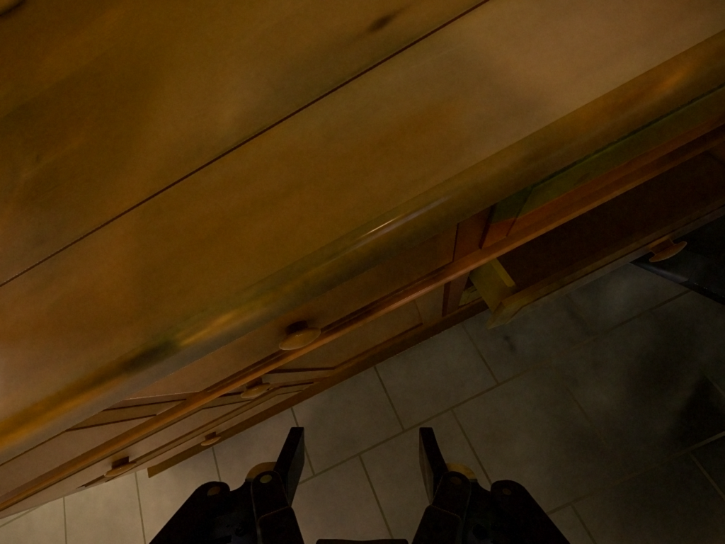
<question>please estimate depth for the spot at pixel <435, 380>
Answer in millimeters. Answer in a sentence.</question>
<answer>The z-distance from the camera to the spot at pixel <435, 380> is 884 millimeters.</answer>
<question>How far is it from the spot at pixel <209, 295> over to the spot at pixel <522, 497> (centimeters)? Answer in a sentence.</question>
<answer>Between the spot at pixel <209, 295> and the spot at pixel <522, 497>, the distance is 15.2 centimeters.</answer>
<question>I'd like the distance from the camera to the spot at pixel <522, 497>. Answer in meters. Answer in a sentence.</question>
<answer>The z-distance from the camera to the spot at pixel <522, 497> is 0.112 meters.</answer>
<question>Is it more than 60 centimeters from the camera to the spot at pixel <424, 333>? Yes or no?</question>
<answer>yes</answer>
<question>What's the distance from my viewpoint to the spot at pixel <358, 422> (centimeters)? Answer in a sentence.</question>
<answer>The spot at pixel <358, 422> has a depth from the camera of 90.0 centimeters.</answer>
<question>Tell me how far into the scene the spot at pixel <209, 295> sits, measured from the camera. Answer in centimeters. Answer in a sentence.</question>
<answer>Looking through the camera, the spot at pixel <209, 295> is about 13.7 centimeters away.</answer>
